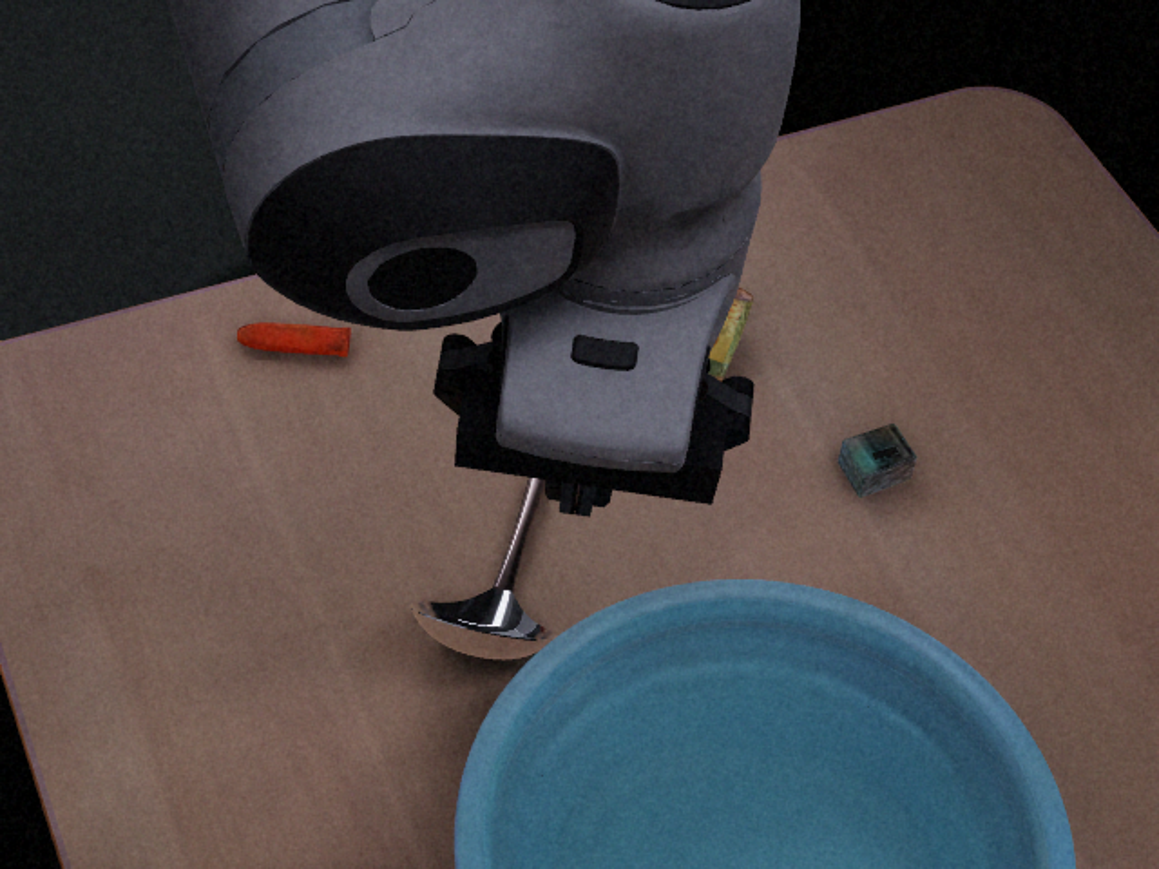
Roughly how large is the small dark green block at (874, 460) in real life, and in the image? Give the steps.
Real size ≈ 3.8 cm
Edge pixels: (842, 472), (910, 447)
Size in pixels = sqrt((910 - 842)^2 + (472 - 447)^2) = 72 px
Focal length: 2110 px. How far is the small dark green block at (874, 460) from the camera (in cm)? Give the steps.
Distance from the camera = focal length * real size / size in pixels = 2110 * 3.8 / 72 = 111.4 cm
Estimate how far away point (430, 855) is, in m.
0.97
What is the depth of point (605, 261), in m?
0.68
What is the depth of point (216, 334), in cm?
115.8
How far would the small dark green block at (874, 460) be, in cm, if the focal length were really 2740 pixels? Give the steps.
Distance from the camera = focal length * real size / size in pixels = 2740 * 3.8 / 72 = 144.6 cm
